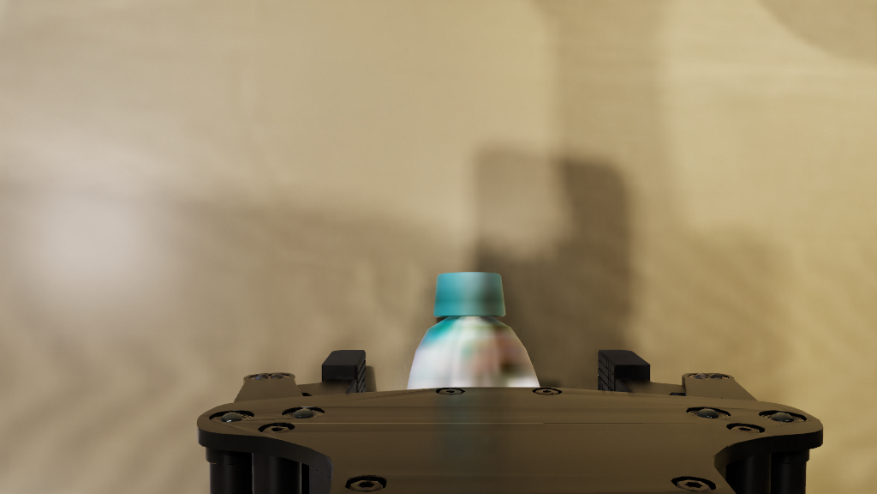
[request] How do I reposition the tool tip sideways and up or down so it's aimed at the surface at <478, 273>? No need to be exact. Answer in a sentence.
[reply] 0 inches left and 1 inch up should do it.
[request] Left or right: which way must the jaws travel to line up with the surface at <527, 368>? Tell me briefly.
[reply] Right.
